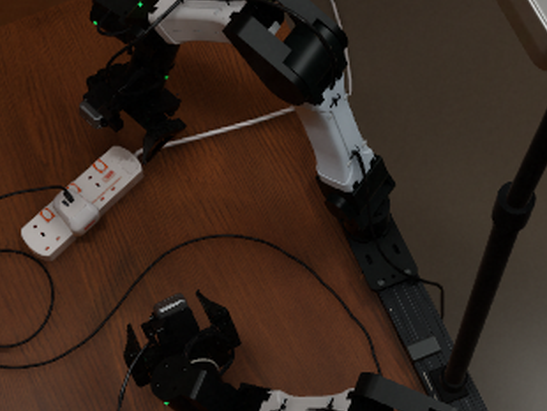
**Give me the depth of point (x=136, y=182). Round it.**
The depth is 1.8 m.

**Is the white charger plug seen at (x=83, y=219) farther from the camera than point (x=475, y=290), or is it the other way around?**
The white charger plug seen at (x=83, y=219) sits farther back.

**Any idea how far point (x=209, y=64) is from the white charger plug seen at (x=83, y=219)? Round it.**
Roughly 0.3 m.

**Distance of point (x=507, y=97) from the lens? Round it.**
2.7 m, roughly.

